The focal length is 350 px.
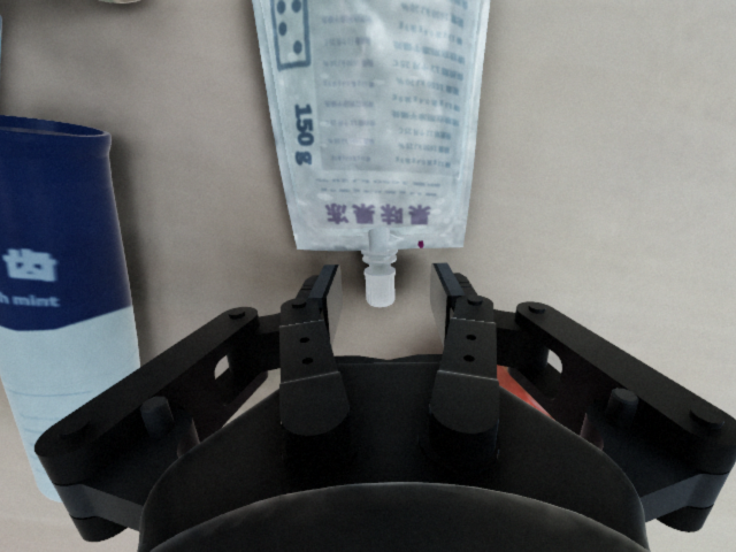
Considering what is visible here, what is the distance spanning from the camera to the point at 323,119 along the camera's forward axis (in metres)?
0.127

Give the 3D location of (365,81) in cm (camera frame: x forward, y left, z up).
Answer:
(11.8, 0.1, 6.6)

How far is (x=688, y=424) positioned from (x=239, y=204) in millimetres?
169

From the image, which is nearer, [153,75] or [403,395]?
[403,395]

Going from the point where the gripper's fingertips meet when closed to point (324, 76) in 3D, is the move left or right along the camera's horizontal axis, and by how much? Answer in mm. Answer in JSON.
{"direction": "left", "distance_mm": 23}

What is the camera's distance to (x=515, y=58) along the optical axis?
0.136 m

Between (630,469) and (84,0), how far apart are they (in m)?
0.223

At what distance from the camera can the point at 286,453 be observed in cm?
6.2

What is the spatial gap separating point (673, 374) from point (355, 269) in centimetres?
19.1

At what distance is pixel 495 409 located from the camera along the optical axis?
2.34 inches

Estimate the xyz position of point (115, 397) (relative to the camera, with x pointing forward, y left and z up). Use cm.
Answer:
(7.9, 5.5, -2.7)

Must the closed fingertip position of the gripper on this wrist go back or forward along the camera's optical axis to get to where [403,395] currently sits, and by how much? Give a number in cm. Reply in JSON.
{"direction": "back", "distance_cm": 8.0}

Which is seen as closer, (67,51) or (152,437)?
(152,437)

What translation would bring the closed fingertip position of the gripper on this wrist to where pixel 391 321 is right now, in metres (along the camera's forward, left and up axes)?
(0.030, -0.005, -0.019)

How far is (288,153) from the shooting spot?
145 mm

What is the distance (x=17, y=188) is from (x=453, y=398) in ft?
0.502

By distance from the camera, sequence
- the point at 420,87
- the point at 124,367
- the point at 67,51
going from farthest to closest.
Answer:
the point at 124,367, the point at 67,51, the point at 420,87

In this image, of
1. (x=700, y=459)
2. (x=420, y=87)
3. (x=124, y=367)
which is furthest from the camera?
(x=124, y=367)

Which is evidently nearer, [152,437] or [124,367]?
[152,437]

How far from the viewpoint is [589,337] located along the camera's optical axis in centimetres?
9.2

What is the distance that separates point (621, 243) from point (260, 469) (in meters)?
0.181

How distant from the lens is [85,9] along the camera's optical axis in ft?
0.453

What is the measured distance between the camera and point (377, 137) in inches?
5.00

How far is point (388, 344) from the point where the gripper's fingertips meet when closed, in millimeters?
48

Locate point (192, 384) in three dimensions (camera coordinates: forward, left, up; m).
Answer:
(0.089, 0.044, -0.027)

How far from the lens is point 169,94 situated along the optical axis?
14.8cm
